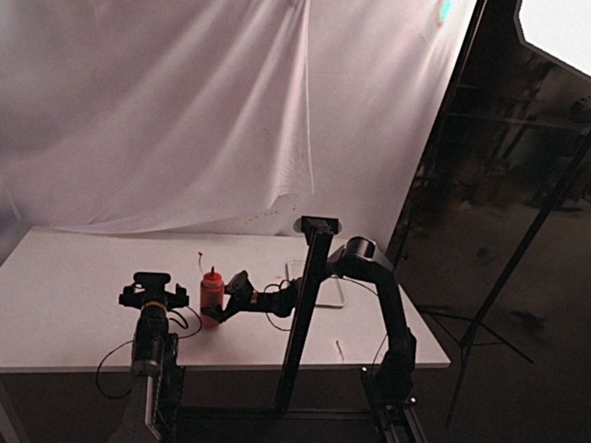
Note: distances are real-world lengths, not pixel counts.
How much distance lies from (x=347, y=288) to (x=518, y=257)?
3.065 feet

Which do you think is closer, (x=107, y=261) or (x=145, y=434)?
(x=145, y=434)

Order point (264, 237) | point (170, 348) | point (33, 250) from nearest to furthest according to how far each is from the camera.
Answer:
point (170, 348)
point (33, 250)
point (264, 237)

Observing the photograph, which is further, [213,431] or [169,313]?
[169,313]

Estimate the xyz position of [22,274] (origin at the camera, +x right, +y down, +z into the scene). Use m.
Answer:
(-0.902, 0.174, 1.111)

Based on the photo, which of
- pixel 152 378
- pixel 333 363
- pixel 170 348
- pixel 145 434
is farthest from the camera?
pixel 333 363

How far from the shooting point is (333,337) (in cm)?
111.1

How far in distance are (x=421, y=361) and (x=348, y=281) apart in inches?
15.54

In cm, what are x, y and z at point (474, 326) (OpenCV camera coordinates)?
(94.6, 56.4, 196.1)

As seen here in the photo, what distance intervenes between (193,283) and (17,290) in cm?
54.3

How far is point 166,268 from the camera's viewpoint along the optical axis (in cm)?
126.6

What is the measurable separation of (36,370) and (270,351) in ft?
2.028

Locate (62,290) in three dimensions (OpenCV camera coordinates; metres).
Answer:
(-0.746, 0.218, 1.082)

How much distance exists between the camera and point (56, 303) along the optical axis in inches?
40.43

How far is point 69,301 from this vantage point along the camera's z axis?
1.045m

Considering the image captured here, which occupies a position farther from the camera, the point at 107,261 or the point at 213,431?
the point at 107,261

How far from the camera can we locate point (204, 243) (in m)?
1.449

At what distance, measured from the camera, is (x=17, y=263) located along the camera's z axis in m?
1.155

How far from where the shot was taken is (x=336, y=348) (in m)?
1.071

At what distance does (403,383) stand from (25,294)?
3.705 feet

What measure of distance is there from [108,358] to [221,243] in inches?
26.19

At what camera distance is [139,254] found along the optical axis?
1314mm

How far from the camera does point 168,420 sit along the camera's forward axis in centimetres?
76.5
